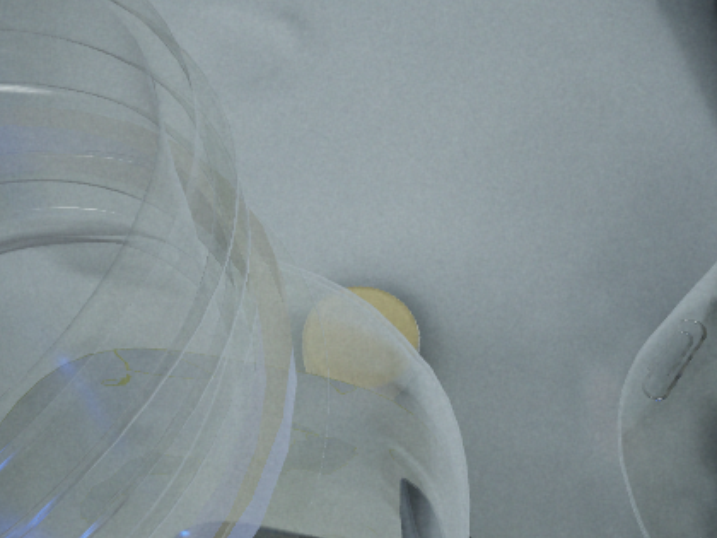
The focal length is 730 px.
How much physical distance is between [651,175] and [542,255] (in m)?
0.050

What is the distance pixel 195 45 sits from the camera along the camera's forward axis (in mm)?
254

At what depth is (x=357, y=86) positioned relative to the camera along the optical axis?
24.8 centimetres

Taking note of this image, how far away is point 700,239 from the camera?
0.728ft

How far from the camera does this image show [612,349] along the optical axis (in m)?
0.201

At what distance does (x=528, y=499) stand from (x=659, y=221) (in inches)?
3.84

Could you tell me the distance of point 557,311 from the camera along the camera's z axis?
8.14 inches

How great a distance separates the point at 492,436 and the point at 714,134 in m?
0.133

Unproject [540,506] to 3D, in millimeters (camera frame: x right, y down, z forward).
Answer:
(44, 58, 179)

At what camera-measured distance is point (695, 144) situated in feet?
0.792

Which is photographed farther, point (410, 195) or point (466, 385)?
point (410, 195)

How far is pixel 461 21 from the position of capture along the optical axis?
26.6 cm

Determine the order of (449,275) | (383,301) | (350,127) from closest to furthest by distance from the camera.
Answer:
(383,301), (449,275), (350,127)

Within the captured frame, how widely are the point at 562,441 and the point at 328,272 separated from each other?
0.254 ft

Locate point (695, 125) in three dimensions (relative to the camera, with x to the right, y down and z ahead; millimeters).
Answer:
(111, -47, 246)

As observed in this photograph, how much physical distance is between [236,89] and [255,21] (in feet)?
0.109

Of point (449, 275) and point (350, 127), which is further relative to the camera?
point (350, 127)

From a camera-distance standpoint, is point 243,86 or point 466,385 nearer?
point 466,385

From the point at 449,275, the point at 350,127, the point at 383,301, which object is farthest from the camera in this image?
the point at 350,127

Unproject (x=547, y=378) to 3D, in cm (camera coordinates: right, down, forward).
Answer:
(5.0, 2.9, 19.6)

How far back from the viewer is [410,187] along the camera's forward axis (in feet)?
0.745

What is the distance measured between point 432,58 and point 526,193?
6.3 cm

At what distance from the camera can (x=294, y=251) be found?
0.698 ft
